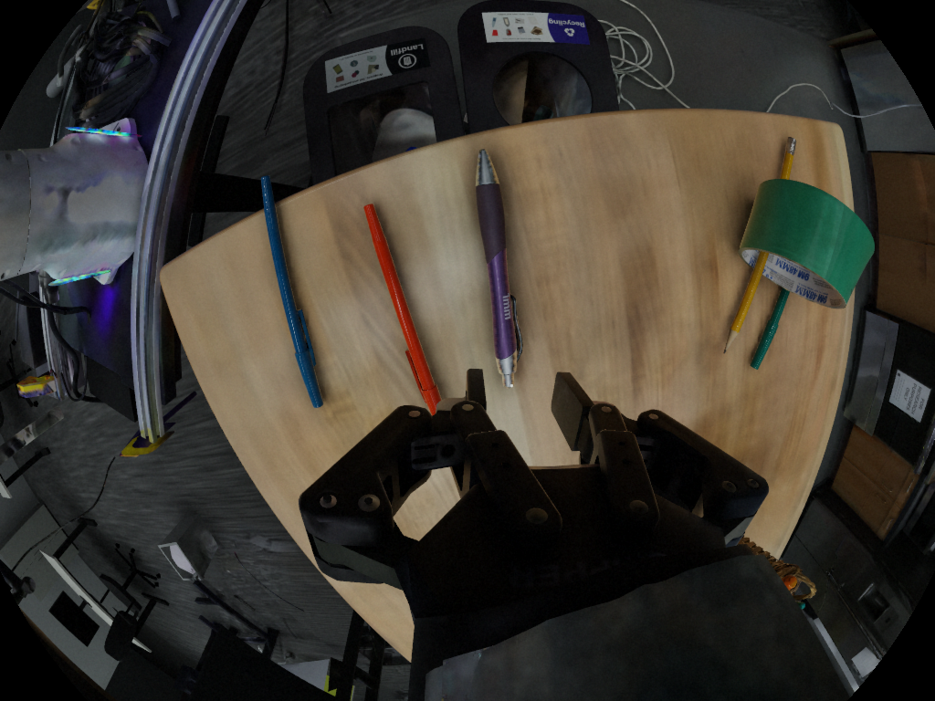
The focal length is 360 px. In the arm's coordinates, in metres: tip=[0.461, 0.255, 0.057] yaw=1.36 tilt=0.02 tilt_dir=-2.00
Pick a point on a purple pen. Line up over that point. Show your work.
Purple pen: pixel (492, 228)
Going straight down, the gripper lands at: (510, 360)
Offset right in the picture ≈ -0.016 m
Offset up in the picture ≈ 0.073 m
Picture right, in the arm's axes = (cos(yaw), sin(yaw)) = (cos(1.36), sin(1.36)) = (0.209, 0.978)
Picture up, in the arm's axes = (-sin(yaw), cos(yaw)) = (-0.978, 0.209)
Move = offset right × picture right + offset up × picture up = -0.016 × (0.209, 0.978) + 0.073 × (-0.978, 0.209) = (-0.075, 0.000) m
New position = tip + move = (0.461, 0.255) + (-0.075, 0.000) = (0.386, 0.255) m
Distance to move = √((-0.075)² + 0.000²) = 0.075 m
Lined up before moving (within 0.02 m)? 0.075 ≥ 0.02, so no
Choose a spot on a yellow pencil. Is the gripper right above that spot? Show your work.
Yellow pencil: pixel (744, 310)
Going straight down, the gripper lands at: (510, 360)
Offset right in the picture ≈ 0.166 m
Offset up in the picture ≈ 0.044 m
Picture right, in the arm's axes = (cos(yaw), sin(yaw)) = (cos(1.36), sin(1.36)) = (0.209, 0.978)
Picture up, in the arm's axes = (-sin(yaw), cos(yaw)) = (-0.978, 0.209)
Move = offset right × picture right + offset up × picture up = 0.166 × (0.209, 0.978) + 0.044 × (-0.978, 0.209) = (-0.008, 0.172) m
New position = tip + move = (0.461, 0.255) + (-0.008, 0.172) = (0.453, 0.427) m
Distance to move = √((-0.008)² + 0.172²) = 0.172 m
Lined up (within 0.02 m)? 0.172 ≥ 0.02, so no
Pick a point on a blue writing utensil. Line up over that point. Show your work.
Blue writing utensil: pixel (275, 245)
Going straight down, the gripper lands at: (510, 360)
Offset right in the picture ≈ -0.141 m
Offset up in the picture ≈ 0.063 m
Picture right, in the arm's axes = (cos(yaw), sin(yaw)) = (cos(1.36), sin(1.36)) = (0.209, 0.978)
Picture up, in the arm's axes = (-sin(yaw), cos(yaw)) = (-0.978, 0.209)
Move = offset right × picture right + offset up × picture up = -0.141 × (0.209, 0.978) + 0.063 × (-0.978, 0.209) = (-0.091, -0.125) m
New position = tip + move = (0.461, 0.255) + (-0.091, -0.125) = (0.370, 0.130) m
Distance to move = √((-0.091)² + (-0.125)²) = 0.155 m
Lined up before moving (within 0.02 m)? 0.155 ≥ 0.02, so no
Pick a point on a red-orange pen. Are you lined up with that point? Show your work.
Red-orange pen: pixel (394, 295)
Going straight down, the gripper lands at: (510, 360)
Offset right in the picture ≈ -0.067 m
Offset up in the picture ≈ 0.034 m
Picture right, in the arm's axes = (cos(yaw), sin(yaw)) = (cos(1.36), sin(1.36)) = (0.209, 0.978)
Picture up, in the arm's axes = (-sin(yaw), cos(yaw)) = (-0.978, 0.209)
Move = offset right × picture right + offset up × picture up = -0.067 × (0.209, 0.978) + 0.034 × (-0.978, 0.209) = (-0.047, -0.058) m
New position = tip + move = (0.461, 0.255) + (-0.047, -0.058) = (0.414, 0.197) m
Distance to move = √((-0.047)² + (-0.058)²) = 0.075 m
Lined up (within 0.02 m)? 0.075 ≥ 0.02, so no
